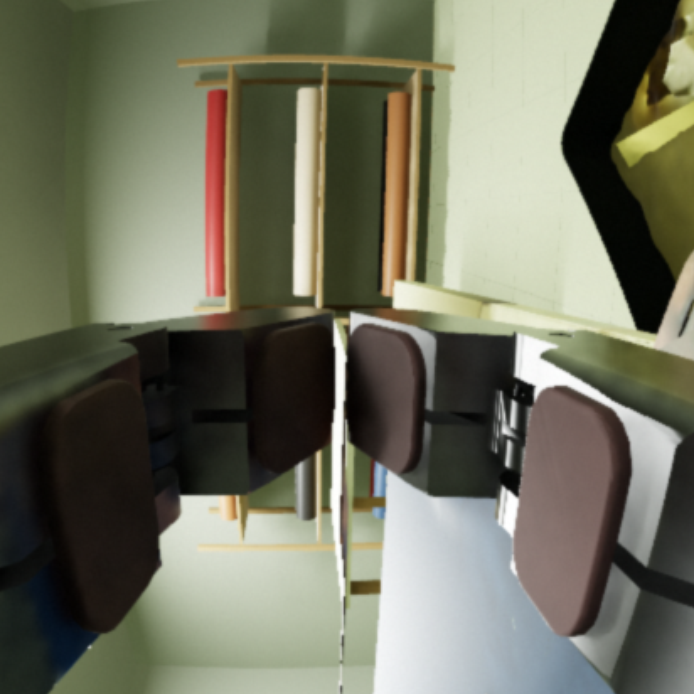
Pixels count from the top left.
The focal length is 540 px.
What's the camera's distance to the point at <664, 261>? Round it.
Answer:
75 centimetres
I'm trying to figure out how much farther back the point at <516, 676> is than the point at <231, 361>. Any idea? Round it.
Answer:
26 centimetres
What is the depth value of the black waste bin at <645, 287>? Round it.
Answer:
72 centimetres
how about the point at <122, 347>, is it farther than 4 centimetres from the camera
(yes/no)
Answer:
Yes
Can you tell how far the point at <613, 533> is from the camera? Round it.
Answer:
5 centimetres
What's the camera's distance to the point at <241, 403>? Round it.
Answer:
10 centimetres
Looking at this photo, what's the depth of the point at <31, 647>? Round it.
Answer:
5 centimetres
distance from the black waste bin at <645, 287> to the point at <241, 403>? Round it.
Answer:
77 centimetres
